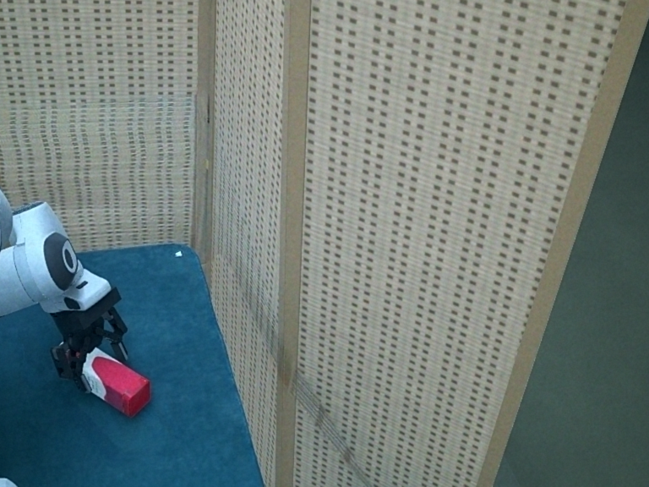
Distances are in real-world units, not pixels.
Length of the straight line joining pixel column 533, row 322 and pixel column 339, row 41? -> approximately 0.56 m
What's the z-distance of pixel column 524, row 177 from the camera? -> approximately 1.32 m
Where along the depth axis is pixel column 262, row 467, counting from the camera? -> approximately 2.13 m
